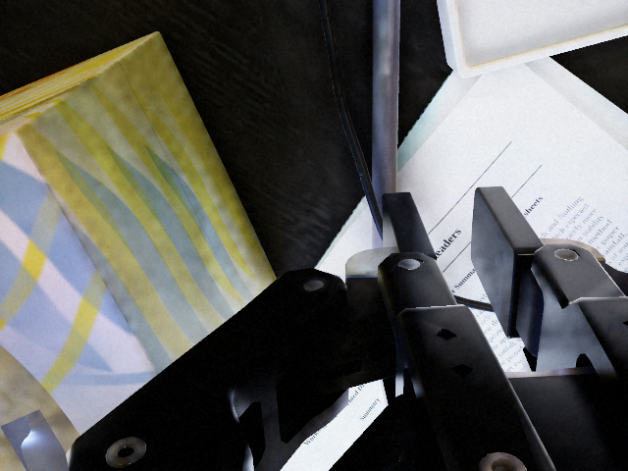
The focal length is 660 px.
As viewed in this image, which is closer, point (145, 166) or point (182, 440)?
point (182, 440)

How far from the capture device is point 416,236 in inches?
5.64

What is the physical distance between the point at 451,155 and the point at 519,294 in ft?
0.390

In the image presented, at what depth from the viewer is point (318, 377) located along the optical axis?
0.124 metres

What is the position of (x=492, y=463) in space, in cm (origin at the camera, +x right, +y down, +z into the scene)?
(2.0, 2.5, 7.4)

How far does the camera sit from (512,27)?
0.215 m

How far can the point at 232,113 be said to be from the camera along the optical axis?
24.3cm

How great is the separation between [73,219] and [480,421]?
0.081 meters

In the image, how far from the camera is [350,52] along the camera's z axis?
0.770ft

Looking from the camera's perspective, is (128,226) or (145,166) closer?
(128,226)

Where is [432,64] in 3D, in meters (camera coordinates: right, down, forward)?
(0.042, -0.061, 0.237)

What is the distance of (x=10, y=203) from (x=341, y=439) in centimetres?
22.4

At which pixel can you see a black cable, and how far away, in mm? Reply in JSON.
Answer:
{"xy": [331, 34], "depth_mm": 228}

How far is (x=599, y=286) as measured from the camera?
0.379 feet

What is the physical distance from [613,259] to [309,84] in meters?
0.142

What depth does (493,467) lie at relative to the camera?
74 millimetres

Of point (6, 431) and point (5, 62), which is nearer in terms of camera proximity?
point (6, 431)

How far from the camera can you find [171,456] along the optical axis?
8.3cm
